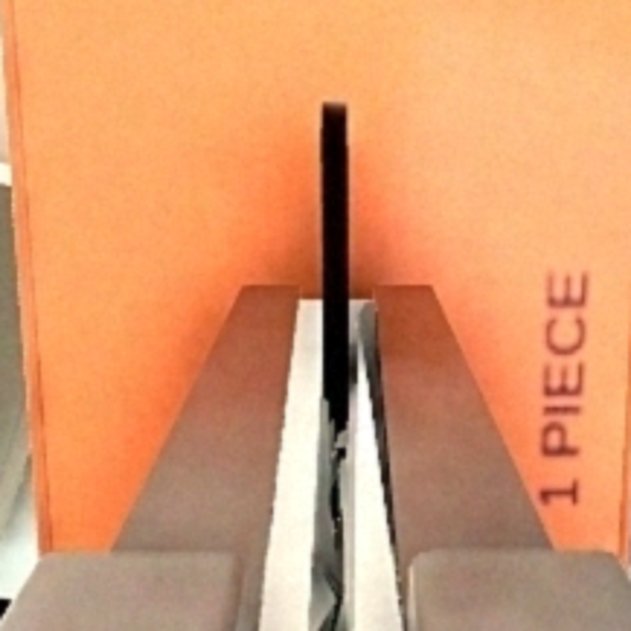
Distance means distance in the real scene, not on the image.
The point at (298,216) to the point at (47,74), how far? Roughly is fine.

1 inch

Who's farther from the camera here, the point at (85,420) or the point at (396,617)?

The point at (85,420)

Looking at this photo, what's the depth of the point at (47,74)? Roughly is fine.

3 inches

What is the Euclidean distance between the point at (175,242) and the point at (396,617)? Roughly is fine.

2 inches

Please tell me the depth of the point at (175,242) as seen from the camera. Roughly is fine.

3 inches

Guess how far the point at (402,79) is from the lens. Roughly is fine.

3 inches

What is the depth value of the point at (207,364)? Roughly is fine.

2 inches

